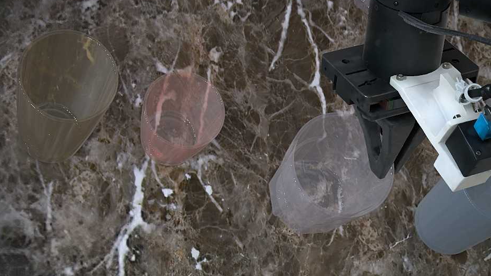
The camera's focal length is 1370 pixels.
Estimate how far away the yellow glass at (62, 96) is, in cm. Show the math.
Actual size ≈ 8.2 cm
Edge pixels: (16, 96), (115, 96)
Size in pixels = 115 − 16 = 99 px
Distance = focal length × actual size / size in pixels = 1370 × 8.2 / 99 = 113.5 cm
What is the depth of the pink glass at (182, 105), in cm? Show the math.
Actual size ≈ 8.5 cm
Edge pixels: (182, 71), (182, 162)
Size in pixels = 162 − 71 = 91 px
Distance = focal length × actual size / size in pixels = 1370 × 8.5 / 91 = 128.0 cm
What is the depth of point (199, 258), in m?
1.26
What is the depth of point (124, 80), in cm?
130.0
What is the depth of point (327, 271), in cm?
128.8
